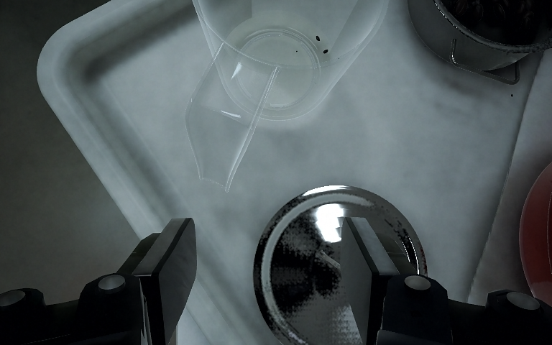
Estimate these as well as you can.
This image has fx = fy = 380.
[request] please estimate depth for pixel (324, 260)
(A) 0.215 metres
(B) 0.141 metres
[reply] (A) 0.215 metres
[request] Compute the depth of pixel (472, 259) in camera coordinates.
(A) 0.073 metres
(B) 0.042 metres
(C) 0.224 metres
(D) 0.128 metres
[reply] (C) 0.224 metres
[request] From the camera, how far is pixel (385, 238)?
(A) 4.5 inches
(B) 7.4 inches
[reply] (A) 4.5 inches
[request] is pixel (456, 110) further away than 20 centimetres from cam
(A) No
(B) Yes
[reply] (B) Yes
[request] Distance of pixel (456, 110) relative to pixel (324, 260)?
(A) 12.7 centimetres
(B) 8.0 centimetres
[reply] (A) 12.7 centimetres
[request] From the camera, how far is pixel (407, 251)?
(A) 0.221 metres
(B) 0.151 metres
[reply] (A) 0.221 metres
